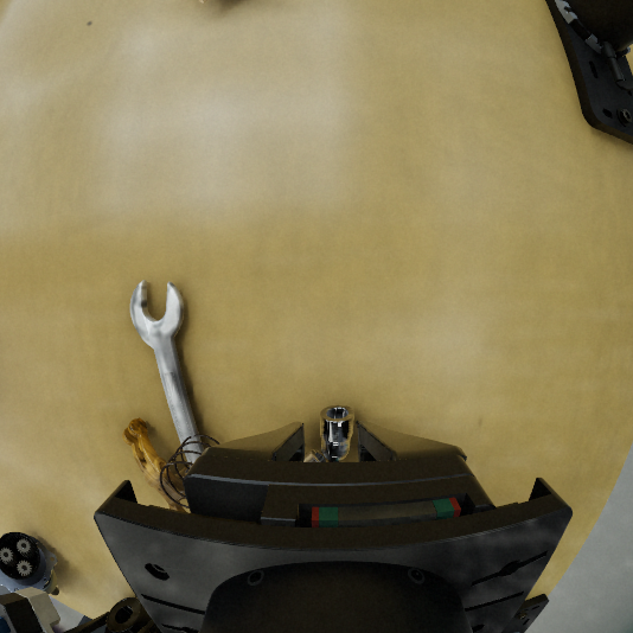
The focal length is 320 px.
Which direction, left or right, aligns the end effector with the spot at pixel <129, 128>?
1: left
2: right
Answer: 1: left
how far is the spot at pixel <491, 13> off the gripper centerline, left or right?
1: 10 cm to the left
2: 10 cm to the right
Answer: 2: 10 cm to the right
The gripper should point straight at the spot at pixel <112, 14>. How far must it move in each in-plane direction?
1: 16 cm to the right; 27 cm down
2: 16 cm to the left; 27 cm up
3: 16 cm to the left; 27 cm down
4: 16 cm to the right; 27 cm up
Answer: 2: 16 cm to the left; 27 cm up
How should the TCP move vertically in its camera image, up or down, to point straight at the spot at pixel <129, 128>?
1: down
2: up
Answer: 2: up
